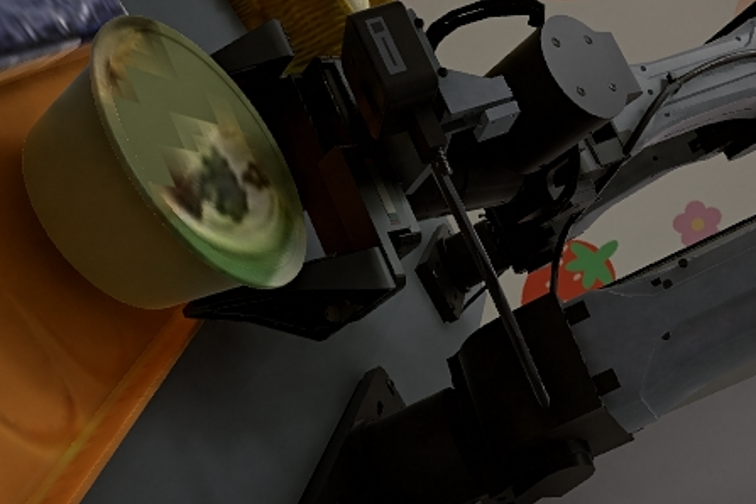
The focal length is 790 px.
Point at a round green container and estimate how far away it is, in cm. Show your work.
Position in the image: (176, 224)
Opposite edges: (78, 74), (237, 287)
Size in pixels = sqrt((237 - 78)**2 + (287 - 74)**2) = 266 px
Physical size ~ 9.0 cm
Distance = focal length * physical size / size in pixels = 790 * 9.0 / 266 = 26.7 cm
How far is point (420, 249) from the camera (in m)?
0.867
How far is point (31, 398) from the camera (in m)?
0.258
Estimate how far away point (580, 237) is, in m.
1.115
